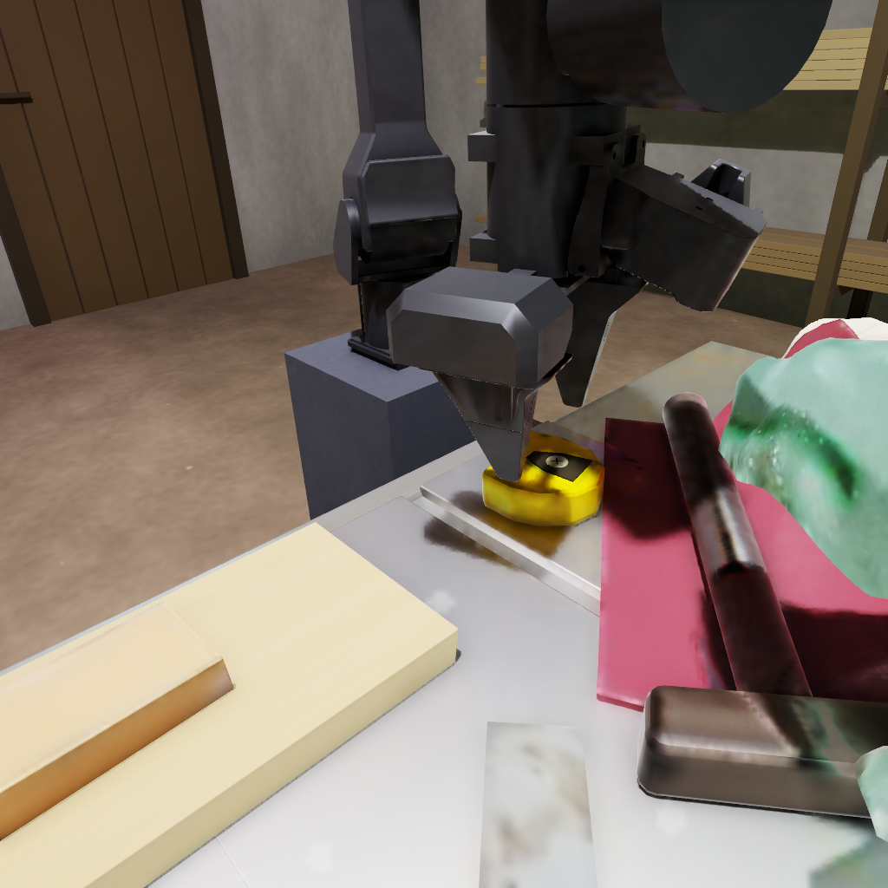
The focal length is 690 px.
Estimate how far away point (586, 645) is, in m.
0.274
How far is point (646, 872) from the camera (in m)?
0.197
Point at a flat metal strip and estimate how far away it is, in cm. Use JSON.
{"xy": [537, 760], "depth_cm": 22.7}
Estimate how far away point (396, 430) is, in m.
0.501
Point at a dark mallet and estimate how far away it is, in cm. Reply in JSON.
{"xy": [819, 746], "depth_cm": 20.2}
